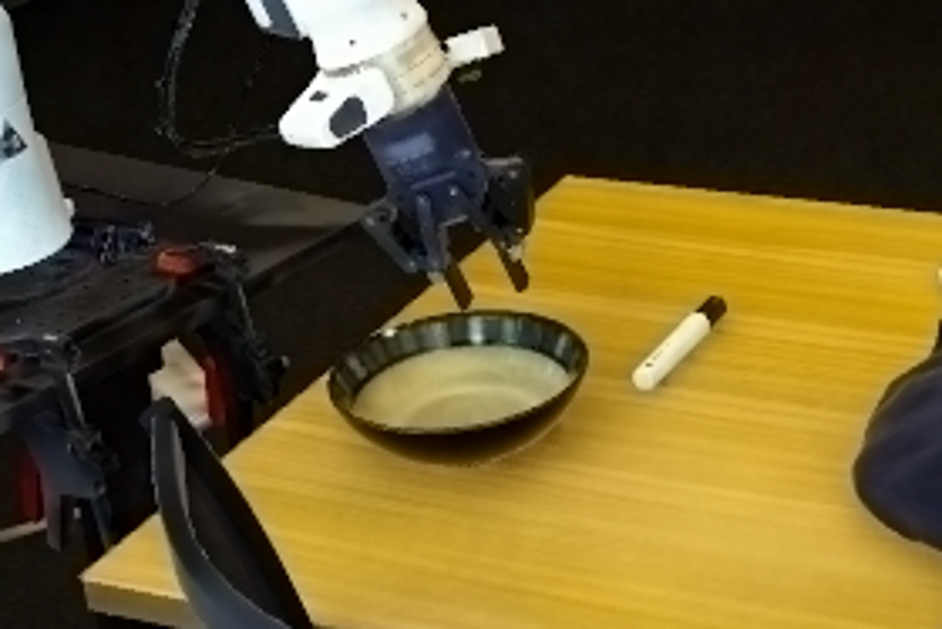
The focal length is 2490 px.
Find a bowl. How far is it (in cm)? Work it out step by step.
Pixel: (395, 385)
Edges: (327, 388), (582, 388)
Span in pixels = 582 - 327 = 255 px
Actual span ≈ 19.9 cm
Depth = focal length × actual span / span in pixels = 2490 × 19.9 / 255 = 194.3 cm
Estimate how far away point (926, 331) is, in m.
2.037
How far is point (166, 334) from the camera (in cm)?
220.0
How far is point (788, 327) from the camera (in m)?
2.065
